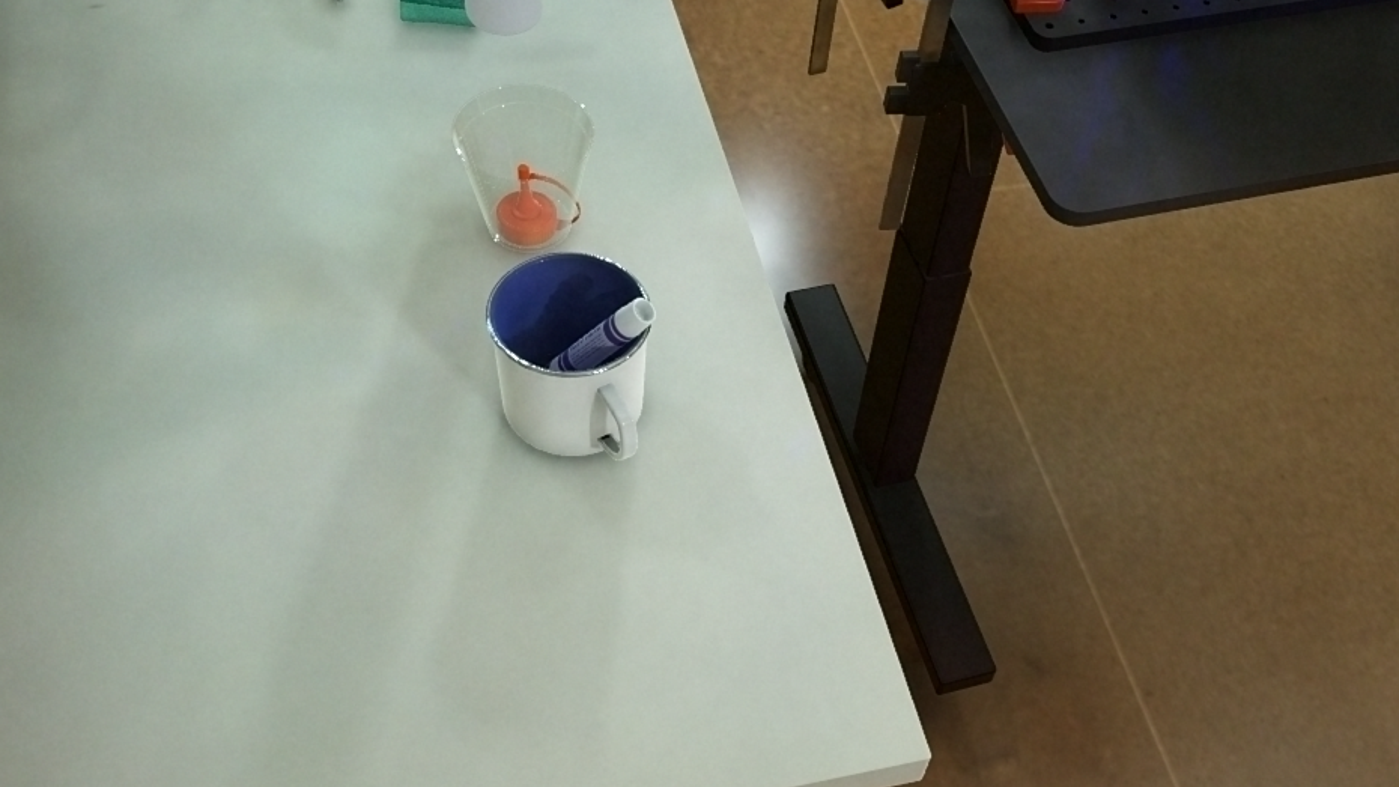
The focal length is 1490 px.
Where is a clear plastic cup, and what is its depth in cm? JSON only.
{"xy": [537, 137], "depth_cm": 101.6}
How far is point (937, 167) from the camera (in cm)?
133.3
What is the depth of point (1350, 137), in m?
1.042
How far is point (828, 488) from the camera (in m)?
0.935
